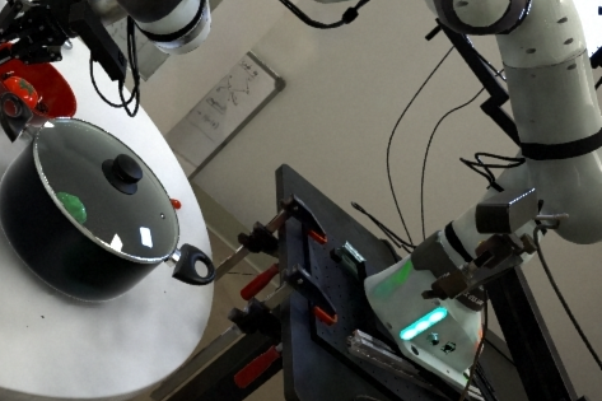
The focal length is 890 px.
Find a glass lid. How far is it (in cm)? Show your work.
Pixel: (84, 181)
Edge pixels: (42, 126), (170, 254)
Span in the image = sqrt((170 - 42)^2 + (254 - 126)^2) = 181 px
True span: about 24.3 cm
Distance from the camera = focal length * true span / span in the image = 890 * 24.3 / 181 = 119.5 cm
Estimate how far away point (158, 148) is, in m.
1.647
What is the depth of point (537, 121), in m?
1.193
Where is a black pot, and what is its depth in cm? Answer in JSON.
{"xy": [102, 273], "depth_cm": 112.8}
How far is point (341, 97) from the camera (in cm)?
293.6
